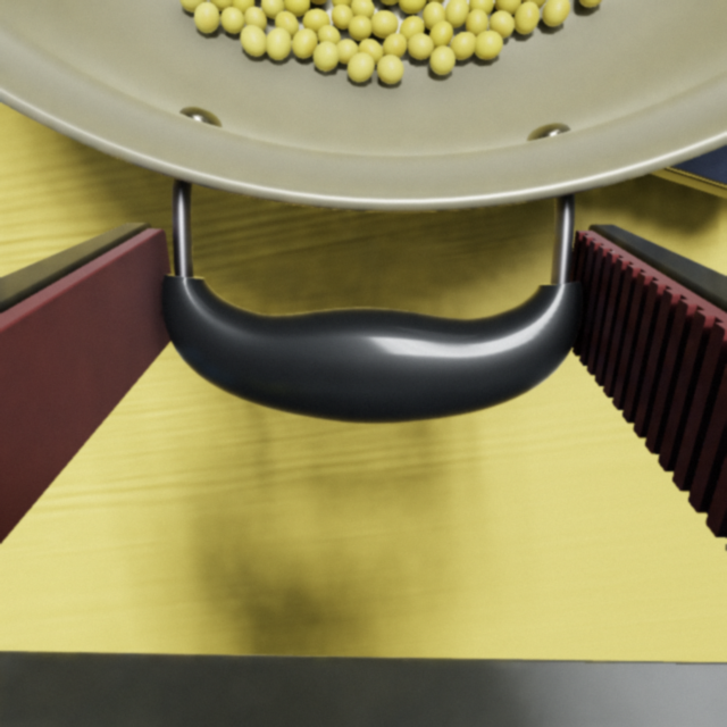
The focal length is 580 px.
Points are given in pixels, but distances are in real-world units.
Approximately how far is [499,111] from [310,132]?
1.92 inches

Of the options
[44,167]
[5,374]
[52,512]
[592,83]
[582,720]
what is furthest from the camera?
[52,512]

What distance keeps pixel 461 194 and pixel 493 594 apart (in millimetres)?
231

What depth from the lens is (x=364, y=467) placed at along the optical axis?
0.880ft

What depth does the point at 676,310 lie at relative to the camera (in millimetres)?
73

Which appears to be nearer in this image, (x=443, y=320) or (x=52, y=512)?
(x=443, y=320)

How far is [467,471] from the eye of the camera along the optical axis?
26.6cm

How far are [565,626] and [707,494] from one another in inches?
9.58

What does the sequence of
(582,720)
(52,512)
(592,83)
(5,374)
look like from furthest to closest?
(52,512) → (592,83) → (5,374) → (582,720)

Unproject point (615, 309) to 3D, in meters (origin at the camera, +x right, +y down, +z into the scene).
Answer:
(0.040, -0.008, 0.092)

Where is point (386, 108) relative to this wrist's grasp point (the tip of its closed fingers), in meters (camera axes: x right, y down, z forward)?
(0.005, -0.049, 0.033)

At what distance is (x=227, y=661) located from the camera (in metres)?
0.02

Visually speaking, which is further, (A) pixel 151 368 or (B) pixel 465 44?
(A) pixel 151 368

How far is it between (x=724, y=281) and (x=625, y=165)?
0.090 feet

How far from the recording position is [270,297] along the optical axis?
0.26 meters

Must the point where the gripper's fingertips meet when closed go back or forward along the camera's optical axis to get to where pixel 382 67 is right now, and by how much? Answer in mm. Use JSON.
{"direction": "forward", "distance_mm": 32}

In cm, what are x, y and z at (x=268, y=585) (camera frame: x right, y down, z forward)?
(-4.6, 10.7, 28.1)

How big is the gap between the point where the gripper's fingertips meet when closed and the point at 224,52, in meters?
0.08

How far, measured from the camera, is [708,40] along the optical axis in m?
0.13

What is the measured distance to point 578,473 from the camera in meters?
0.26

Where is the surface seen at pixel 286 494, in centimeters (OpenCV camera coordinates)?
(-3.6, 6.1, 27.2)

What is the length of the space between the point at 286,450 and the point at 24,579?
0.488 feet

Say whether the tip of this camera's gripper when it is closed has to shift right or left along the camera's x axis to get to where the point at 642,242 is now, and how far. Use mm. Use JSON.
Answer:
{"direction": "right", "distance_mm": 45}

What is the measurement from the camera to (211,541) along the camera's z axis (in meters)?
0.28

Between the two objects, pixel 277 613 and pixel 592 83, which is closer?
pixel 592 83

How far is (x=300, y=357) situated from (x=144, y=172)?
187mm

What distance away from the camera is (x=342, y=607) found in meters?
0.28
